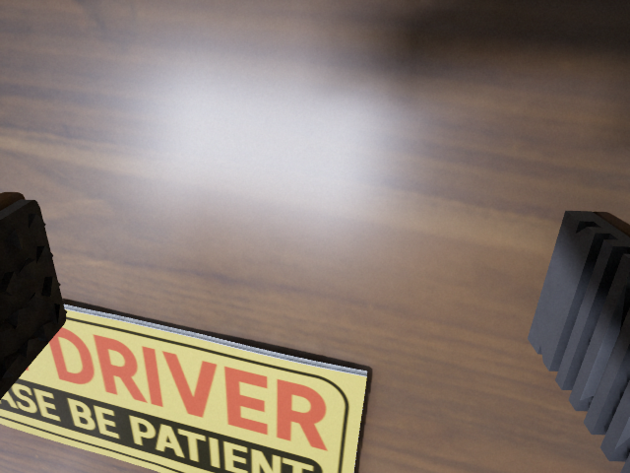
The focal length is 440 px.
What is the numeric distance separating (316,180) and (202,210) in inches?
1.83

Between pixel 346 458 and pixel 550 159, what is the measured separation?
0.148m

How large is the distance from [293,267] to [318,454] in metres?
0.093

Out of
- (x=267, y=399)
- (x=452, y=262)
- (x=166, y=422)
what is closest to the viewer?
(x=452, y=262)

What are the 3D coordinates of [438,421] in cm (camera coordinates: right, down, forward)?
(4.9, 7.4, 17.8)

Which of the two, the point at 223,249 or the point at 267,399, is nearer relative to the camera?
the point at 223,249

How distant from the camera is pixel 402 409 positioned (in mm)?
180

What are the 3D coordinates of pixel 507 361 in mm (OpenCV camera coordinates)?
(68, 44, 158)

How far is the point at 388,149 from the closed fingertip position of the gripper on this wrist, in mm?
77

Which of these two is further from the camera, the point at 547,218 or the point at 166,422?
the point at 166,422

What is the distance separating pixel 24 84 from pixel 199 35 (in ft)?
0.246

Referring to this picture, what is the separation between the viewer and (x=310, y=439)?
0.645 ft

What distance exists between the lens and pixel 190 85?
0.145m

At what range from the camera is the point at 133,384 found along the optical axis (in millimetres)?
213

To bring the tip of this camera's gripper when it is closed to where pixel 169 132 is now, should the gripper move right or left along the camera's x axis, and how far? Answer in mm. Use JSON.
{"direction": "left", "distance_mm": 49}

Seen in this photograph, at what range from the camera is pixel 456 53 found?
121 millimetres

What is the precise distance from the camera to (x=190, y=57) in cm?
14.2

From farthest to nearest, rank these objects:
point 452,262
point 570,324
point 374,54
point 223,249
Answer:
point 223,249, point 452,262, point 374,54, point 570,324

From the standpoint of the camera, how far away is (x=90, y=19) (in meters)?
0.145

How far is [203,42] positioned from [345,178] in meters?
0.061

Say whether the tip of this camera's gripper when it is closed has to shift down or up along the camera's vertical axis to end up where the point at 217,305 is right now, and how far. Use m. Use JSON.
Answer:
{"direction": "down", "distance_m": 0.023}

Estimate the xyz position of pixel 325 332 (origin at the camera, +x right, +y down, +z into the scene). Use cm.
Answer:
(0.4, 3.8, 17.4)

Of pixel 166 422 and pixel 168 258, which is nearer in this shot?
pixel 168 258

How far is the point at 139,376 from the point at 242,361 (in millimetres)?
59

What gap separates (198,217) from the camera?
16.7 centimetres

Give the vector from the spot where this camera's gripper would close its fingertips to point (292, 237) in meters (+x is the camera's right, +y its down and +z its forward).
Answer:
(-0.007, -0.005, 0.088)

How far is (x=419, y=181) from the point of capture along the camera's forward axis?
13.9cm
